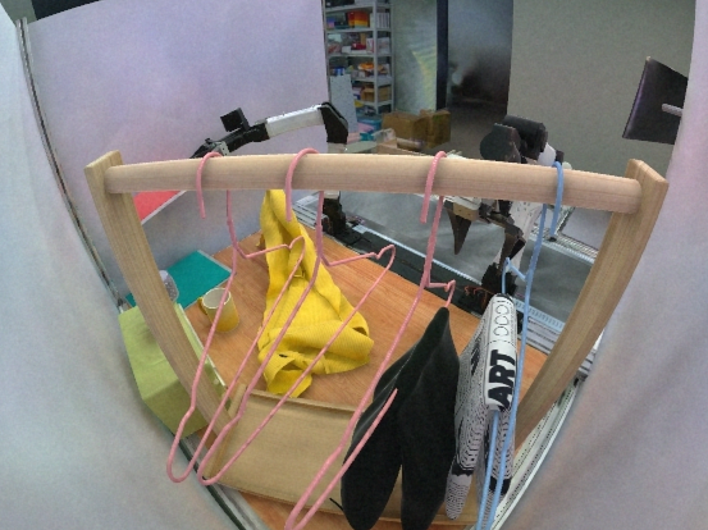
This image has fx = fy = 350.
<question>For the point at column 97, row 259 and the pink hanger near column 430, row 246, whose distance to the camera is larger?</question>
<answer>The point at column 97, row 259 is more distant.</answer>
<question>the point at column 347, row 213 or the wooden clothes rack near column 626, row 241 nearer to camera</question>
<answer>Pretty sure it's the wooden clothes rack near column 626, row 241.</answer>
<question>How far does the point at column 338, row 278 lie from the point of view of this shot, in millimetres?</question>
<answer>That's 1035 mm.</answer>
